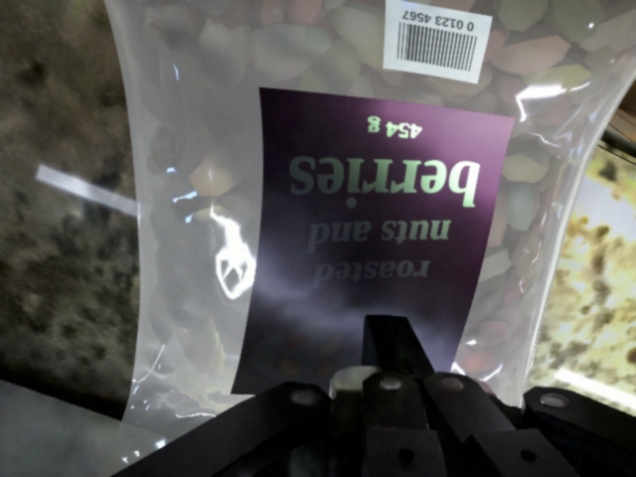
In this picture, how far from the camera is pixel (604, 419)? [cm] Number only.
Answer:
10.9
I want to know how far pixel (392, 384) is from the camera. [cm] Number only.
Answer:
11.7
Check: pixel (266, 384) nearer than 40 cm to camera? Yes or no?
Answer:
Yes
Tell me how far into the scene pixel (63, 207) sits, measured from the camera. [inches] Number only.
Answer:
8.4
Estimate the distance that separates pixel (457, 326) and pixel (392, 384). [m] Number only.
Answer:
0.070
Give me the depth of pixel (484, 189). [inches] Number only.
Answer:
6.4
